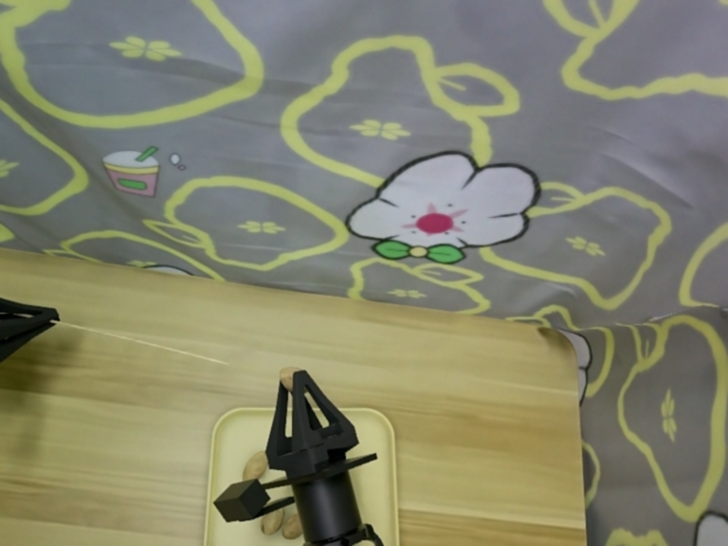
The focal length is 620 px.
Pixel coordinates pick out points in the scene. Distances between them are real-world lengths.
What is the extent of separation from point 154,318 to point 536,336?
0.513 m

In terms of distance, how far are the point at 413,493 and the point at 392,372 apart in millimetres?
152

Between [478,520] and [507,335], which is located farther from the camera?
[507,335]

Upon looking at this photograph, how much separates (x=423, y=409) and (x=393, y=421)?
0.041m

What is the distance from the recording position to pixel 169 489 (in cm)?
72.1

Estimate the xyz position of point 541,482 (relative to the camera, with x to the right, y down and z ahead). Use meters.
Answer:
(0.223, 0.263, 0.775)

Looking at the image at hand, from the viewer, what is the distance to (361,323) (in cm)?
83.4

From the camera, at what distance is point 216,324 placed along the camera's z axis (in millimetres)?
810

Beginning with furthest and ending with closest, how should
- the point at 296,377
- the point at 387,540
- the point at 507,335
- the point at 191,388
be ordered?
the point at 507,335 > the point at 191,388 > the point at 387,540 > the point at 296,377

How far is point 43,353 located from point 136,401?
0.133 metres

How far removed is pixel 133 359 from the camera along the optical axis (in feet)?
2.552

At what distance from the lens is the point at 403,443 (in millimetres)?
775

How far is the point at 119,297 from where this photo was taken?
0.809 metres

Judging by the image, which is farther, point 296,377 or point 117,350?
point 117,350

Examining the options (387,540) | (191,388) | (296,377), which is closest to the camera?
(296,377)

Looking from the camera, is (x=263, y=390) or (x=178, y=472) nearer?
(x=178, y=472)

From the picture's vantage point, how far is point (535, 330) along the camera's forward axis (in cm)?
86.1

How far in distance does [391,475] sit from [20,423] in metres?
0.444

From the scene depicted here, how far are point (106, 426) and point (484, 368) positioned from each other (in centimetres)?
48.1

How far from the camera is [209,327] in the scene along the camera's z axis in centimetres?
80.7

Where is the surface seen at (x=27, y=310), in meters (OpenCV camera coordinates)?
(-0.364, 0.041, 0.672)

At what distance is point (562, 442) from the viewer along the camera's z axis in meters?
0.800

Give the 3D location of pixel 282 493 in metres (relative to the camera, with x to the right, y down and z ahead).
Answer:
(-0.097, 0.260, 0.731)
